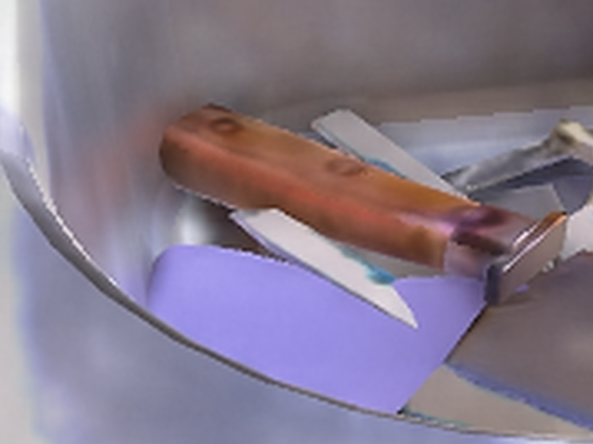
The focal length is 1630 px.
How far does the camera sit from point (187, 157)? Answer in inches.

17.9in.

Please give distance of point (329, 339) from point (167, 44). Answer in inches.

4.1in.

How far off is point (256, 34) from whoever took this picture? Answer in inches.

18.7in.

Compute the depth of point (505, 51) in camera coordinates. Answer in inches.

19.4in.

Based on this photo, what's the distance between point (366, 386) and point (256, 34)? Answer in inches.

5.1in.

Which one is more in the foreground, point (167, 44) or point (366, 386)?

Point (366, 386).

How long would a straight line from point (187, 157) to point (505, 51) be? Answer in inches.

4.1in.

